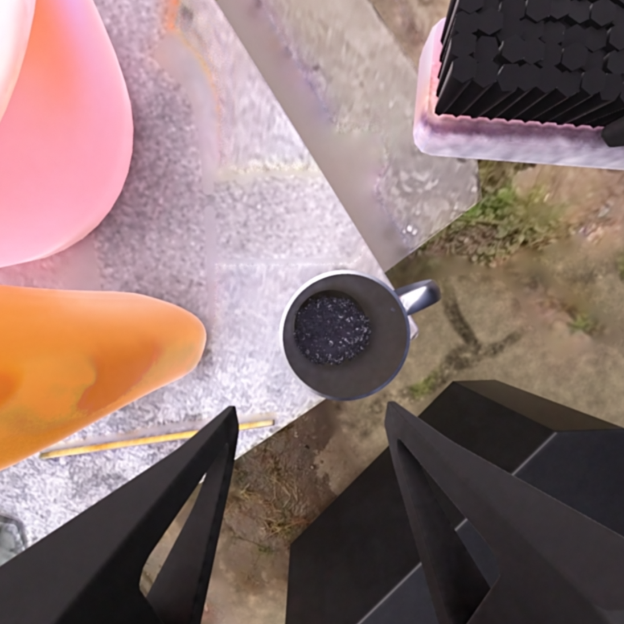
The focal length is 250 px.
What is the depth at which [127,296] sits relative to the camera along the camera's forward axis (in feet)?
0.647

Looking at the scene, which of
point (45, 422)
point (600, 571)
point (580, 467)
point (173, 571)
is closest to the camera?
point (600, 571)

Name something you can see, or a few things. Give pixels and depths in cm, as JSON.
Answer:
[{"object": "thin yellow-tan stick", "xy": [62, 453], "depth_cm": 23.2}]

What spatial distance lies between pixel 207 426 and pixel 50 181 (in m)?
0.193

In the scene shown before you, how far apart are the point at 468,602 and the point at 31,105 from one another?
27.0cm

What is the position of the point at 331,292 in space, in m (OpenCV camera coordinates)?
(0.018, -0.015, 0.243)

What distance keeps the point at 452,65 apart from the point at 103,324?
18.8cm

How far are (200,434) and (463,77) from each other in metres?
0.157

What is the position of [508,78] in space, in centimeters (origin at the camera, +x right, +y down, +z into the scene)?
(7.2, -8.5, 10.1)

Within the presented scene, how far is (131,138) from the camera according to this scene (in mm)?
232

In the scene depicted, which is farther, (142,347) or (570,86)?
(142,347)

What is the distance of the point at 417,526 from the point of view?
77 mm

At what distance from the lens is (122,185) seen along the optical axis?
236mm

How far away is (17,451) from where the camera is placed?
81mm

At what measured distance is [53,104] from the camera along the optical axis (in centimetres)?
14.3

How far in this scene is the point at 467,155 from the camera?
0.129 metres

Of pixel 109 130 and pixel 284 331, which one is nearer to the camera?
pixel 284 331

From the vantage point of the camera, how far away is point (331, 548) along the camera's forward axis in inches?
15.75
